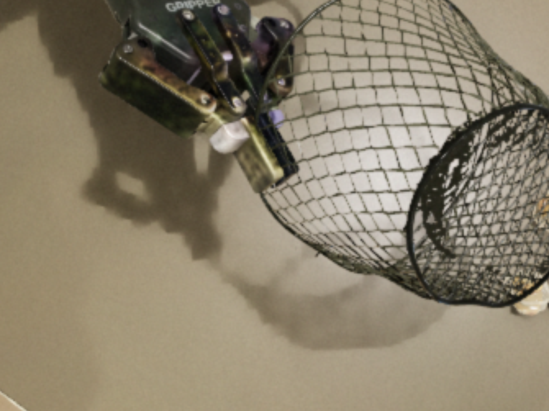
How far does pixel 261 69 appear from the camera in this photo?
37.3 cm

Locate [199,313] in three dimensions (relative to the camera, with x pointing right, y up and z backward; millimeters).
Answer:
(-65, -93, -530)

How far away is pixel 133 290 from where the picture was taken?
1.747ft

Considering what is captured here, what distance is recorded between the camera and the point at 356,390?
0.521 meters

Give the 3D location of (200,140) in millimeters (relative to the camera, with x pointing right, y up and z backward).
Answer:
(-65, 58, -544)

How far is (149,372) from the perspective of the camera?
52.5 cm

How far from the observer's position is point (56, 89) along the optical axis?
0.551 metres

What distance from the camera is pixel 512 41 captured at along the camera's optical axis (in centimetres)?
54.9

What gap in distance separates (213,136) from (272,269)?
22.5 centimetres

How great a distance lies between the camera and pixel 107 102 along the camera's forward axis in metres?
0.549

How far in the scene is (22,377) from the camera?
52.6 cm

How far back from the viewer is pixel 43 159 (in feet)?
1.787

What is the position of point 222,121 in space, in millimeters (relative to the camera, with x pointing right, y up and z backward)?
(-27, 43, -321)

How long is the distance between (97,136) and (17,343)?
8.03 inches
